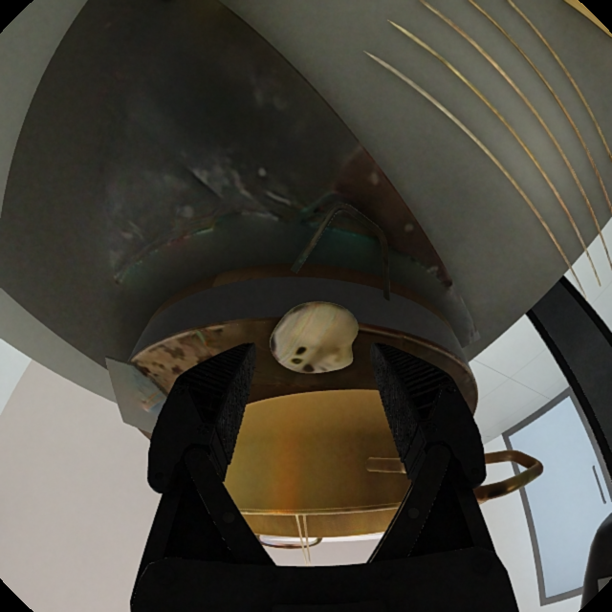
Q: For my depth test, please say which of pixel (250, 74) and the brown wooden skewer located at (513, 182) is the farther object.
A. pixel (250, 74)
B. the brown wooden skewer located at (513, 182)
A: B. the brown wooden skewer located at (513, 182)
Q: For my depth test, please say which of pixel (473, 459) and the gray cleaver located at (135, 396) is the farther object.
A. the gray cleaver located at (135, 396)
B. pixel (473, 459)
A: A. the gray cleaver located at (135, 396)
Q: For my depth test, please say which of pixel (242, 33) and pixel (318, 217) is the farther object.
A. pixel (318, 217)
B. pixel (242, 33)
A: A. pixel (318, 217)
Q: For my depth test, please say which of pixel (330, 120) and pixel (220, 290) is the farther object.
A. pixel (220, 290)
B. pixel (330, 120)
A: A. pixel (220, 290)
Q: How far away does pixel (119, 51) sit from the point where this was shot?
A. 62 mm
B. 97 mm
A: B. 97 mm
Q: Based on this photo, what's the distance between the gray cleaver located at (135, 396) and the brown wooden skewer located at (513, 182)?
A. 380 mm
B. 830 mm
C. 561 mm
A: A. 380 mm
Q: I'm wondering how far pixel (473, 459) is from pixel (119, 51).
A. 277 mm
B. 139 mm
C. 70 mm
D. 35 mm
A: A. 277 mm
